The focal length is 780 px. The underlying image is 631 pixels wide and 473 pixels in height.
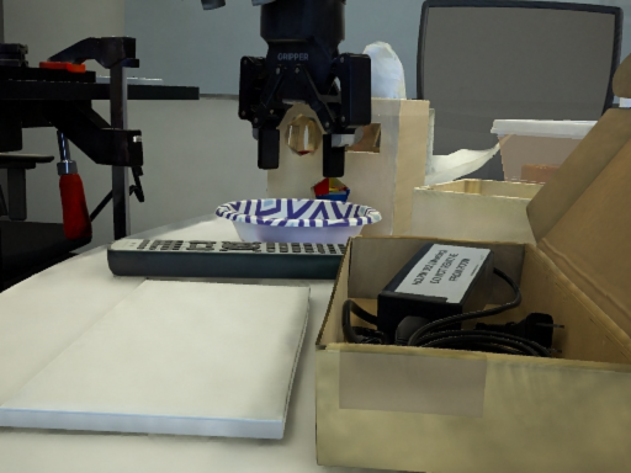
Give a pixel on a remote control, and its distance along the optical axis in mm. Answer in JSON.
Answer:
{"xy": [137, 256], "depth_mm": 576}

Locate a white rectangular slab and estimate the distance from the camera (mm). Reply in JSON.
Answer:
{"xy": [171, 339], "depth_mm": 410}

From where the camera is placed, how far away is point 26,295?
52.5 centimetres

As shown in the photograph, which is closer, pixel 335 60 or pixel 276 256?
pixel 276 256

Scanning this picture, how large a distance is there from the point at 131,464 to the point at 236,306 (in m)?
0.200

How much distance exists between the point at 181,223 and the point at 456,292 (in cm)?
48.0

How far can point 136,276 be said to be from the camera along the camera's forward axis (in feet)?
1.919

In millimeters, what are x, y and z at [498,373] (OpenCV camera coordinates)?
(66, 49, 279)

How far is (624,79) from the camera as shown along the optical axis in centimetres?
52.1

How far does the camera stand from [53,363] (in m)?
0.366

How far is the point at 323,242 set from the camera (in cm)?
66.4

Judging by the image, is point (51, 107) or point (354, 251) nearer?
point (354, 251)

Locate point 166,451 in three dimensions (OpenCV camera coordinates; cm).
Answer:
(-5.7, 8.3, 29.9)

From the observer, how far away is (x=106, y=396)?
0.329 metres

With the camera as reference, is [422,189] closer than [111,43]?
Yes

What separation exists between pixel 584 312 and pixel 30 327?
1.005 feet

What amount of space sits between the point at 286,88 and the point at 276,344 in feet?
1.116

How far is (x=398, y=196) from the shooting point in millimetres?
790

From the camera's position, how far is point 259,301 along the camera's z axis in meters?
0.496
